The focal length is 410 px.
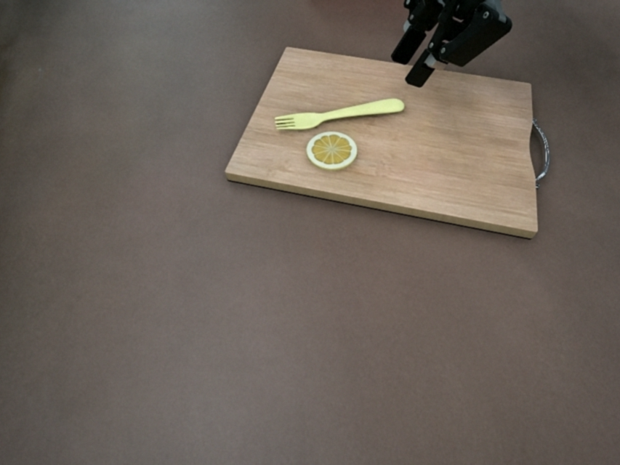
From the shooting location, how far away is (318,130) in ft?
1.605

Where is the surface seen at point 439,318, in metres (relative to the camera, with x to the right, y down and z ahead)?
(0.119, 0.079, 0.374)

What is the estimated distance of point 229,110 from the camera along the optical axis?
0.535 metres

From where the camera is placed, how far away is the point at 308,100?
518 mm

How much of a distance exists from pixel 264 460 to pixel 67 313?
224mm

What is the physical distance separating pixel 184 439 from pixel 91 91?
0.460m

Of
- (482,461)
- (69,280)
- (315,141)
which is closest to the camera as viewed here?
(482,461)

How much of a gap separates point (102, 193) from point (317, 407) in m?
0.326

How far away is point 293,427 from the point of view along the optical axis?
0.330 metres

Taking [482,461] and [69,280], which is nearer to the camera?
[482,461]

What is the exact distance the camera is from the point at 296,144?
0.477 m

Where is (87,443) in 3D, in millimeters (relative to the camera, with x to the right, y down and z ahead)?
(-172, 164, 330)

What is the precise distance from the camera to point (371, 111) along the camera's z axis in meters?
0.494

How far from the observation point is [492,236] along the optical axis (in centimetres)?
42.0

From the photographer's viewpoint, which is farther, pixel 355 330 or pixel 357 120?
pixel 357 120

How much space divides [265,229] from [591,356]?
323 mm

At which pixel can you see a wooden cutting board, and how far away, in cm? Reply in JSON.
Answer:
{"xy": [490, 187], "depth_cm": 43.5}

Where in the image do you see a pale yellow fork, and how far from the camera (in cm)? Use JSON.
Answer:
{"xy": [371, 108], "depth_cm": 49.5}

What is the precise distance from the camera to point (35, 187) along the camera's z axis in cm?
47.4
